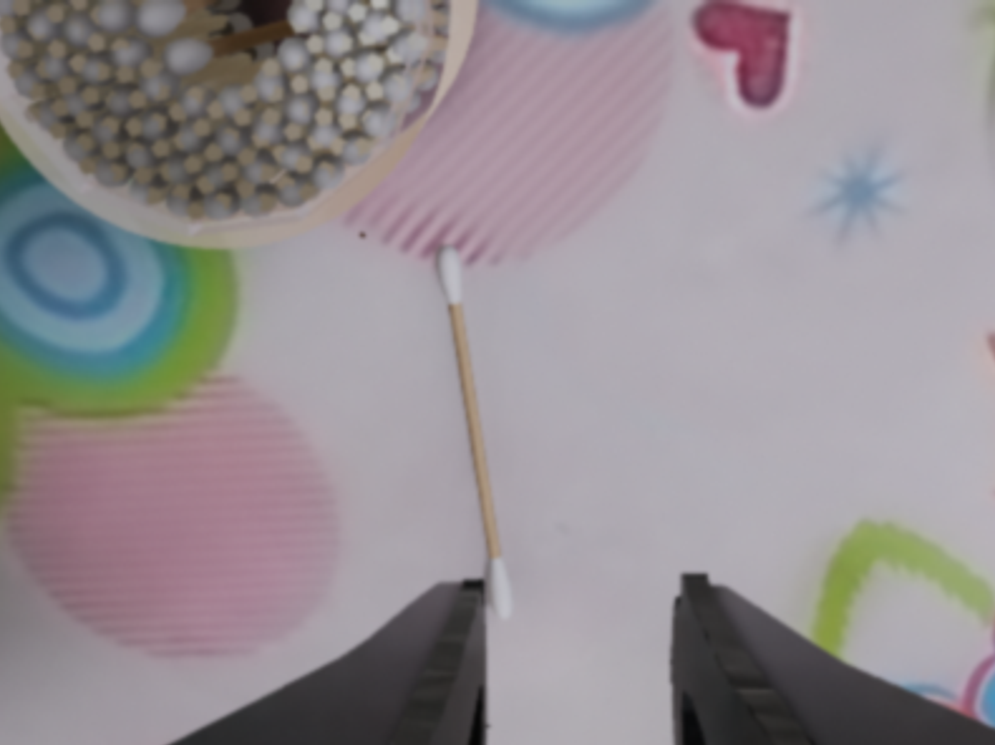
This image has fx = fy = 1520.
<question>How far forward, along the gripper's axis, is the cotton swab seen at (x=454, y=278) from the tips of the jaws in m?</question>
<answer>0.100</answer>
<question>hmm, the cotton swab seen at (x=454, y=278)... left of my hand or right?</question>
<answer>left</answer>
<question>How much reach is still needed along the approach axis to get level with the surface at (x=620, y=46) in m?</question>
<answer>0.108</answer>
